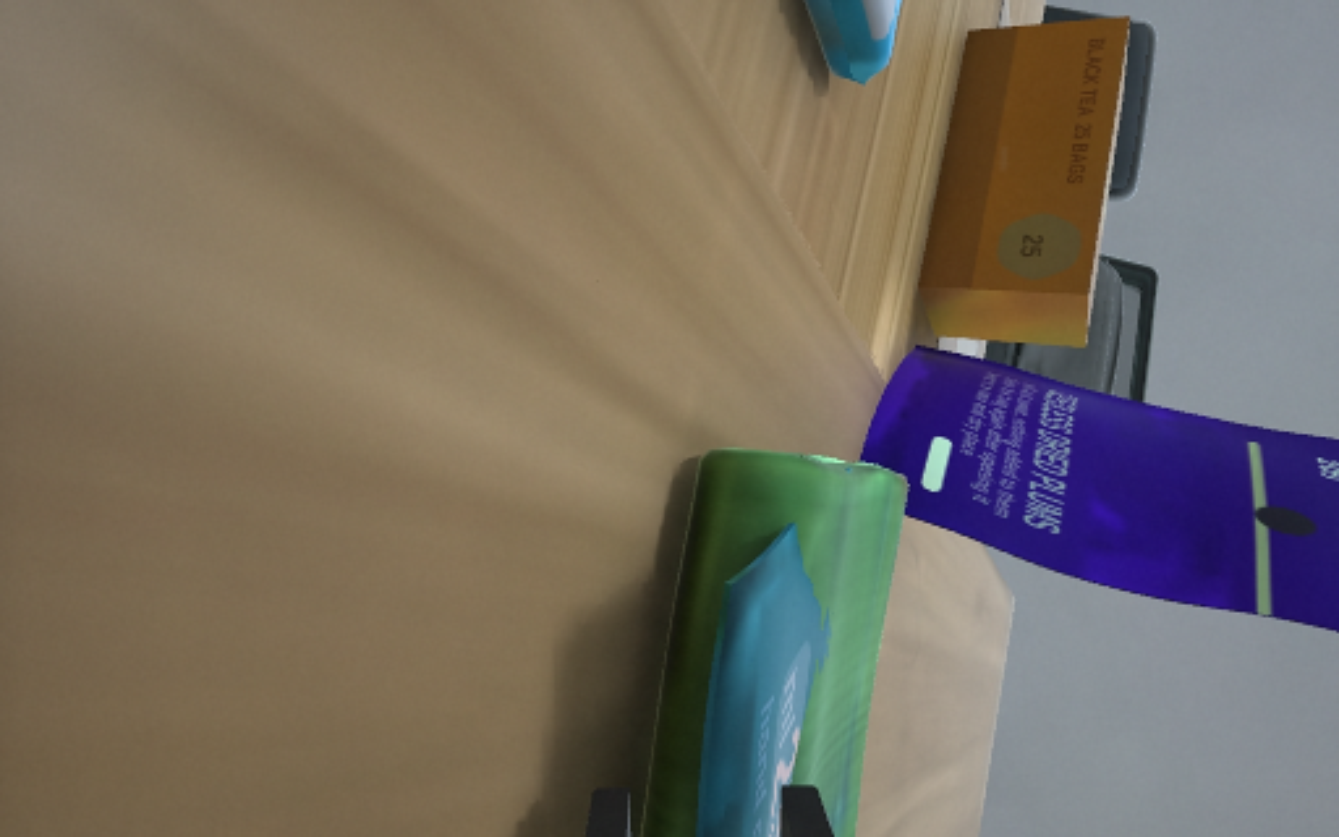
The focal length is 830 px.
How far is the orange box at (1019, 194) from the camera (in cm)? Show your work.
True span ~ 16.5 cm
Edges: (998, 339), (1045, 24)
Apparent span = sqrt((1045 - 998)**2 + (339 - 24)**2) = 318 px
Distance = focal length * true span / apparent span = 830 * 16.5 / 318 = 43.1 cm
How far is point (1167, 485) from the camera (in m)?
0.352
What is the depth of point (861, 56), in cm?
25.4
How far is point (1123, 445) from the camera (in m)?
0.369
